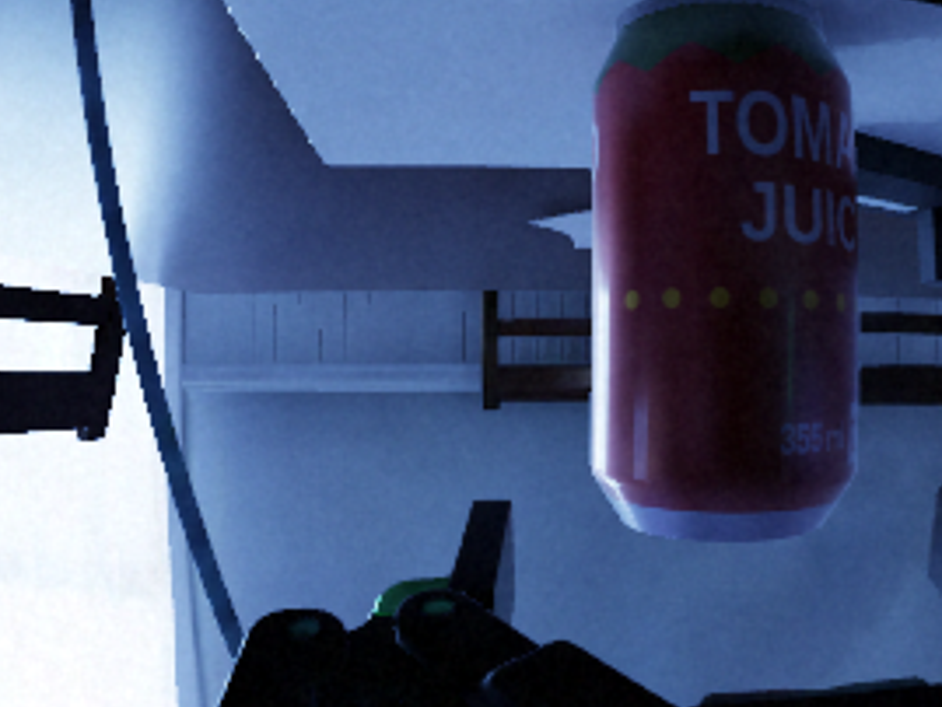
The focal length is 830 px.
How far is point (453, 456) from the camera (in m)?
1.718
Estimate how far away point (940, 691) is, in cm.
9.1
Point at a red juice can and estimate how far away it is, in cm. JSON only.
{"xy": [744, 316], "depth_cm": 16.7}
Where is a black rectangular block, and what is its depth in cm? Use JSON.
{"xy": [901, 176], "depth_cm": 29.4}
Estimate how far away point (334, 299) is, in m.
1.692
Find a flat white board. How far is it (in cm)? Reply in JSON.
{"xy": [393, 26], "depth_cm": 19.5}
